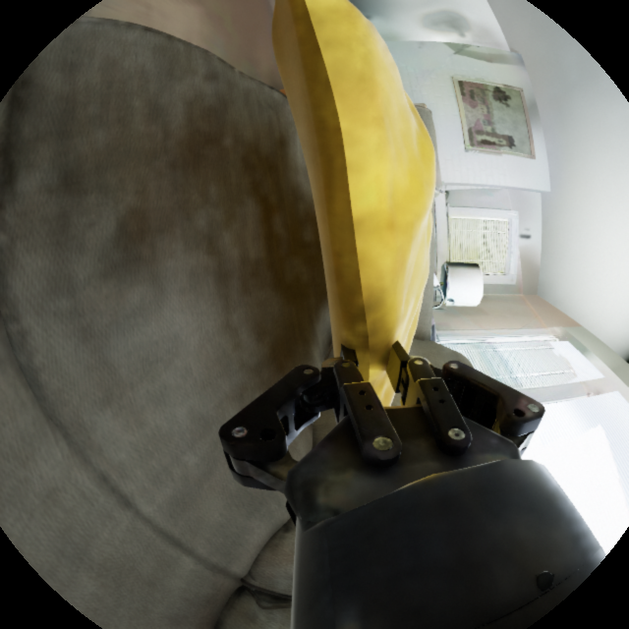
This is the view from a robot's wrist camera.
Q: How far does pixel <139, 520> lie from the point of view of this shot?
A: roughly 10.6 cm
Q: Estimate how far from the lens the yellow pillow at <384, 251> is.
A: roughly 10.7 cm
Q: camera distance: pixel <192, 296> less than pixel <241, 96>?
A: yes
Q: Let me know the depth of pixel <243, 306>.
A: roughly 25.0 cm
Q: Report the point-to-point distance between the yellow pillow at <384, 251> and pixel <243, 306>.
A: roughly 17.5 cm
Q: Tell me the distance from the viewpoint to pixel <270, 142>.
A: roughly 30.0 cm
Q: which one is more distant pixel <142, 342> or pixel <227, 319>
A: pixel <227, 319>
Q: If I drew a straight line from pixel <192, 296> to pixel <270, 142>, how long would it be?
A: roughly 25.0 cm
